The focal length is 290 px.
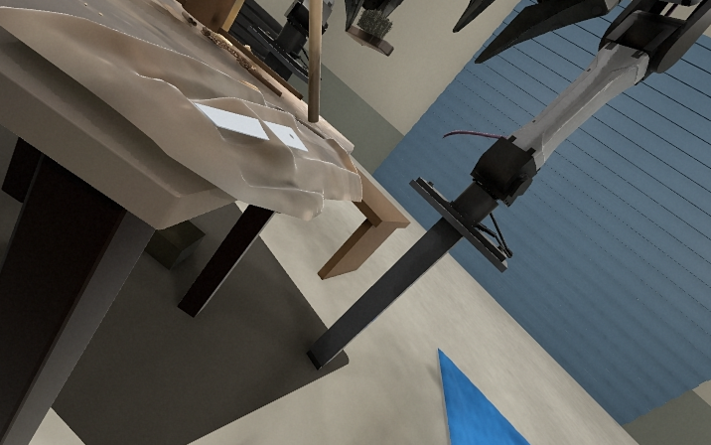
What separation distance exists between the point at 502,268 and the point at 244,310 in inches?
21.53

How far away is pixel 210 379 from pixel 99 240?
1.547 ft

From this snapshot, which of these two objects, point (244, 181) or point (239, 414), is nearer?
point (244, 181)

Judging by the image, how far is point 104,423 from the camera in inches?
14.70

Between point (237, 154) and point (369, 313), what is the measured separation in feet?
1.806

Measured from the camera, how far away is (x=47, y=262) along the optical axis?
14.0 centimetres

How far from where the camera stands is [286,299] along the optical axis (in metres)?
0.782

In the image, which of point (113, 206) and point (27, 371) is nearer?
point (113, 206)

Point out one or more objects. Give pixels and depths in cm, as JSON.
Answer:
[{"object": "low stool", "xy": [359, 245], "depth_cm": 96.6}, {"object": "flat white strip", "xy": [218, 119], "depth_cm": 11.3}, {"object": "blue tarp mat", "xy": [492, 431], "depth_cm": 95.5}, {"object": "wire brush", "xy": [377, 27], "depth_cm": 35.7}, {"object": "brown rag", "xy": [82, 54], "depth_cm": 9.3}]

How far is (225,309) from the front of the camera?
24.76 inches

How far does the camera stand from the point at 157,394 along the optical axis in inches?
17.07

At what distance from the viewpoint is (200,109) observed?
11.0cm

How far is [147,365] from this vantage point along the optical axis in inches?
17.87

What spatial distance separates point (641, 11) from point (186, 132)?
2.117ft

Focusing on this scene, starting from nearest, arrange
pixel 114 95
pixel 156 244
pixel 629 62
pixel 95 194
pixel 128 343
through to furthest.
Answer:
pixel 114 95, pixel 95 194, pixel 629 62, pixel 128 343, pixel 156 244

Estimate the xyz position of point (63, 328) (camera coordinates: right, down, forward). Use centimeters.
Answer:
(-16.0, 5.8, 15.7)

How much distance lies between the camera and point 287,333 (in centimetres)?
69.5

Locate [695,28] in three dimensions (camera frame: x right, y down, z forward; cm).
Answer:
(45.6, -26.0, 38.9)
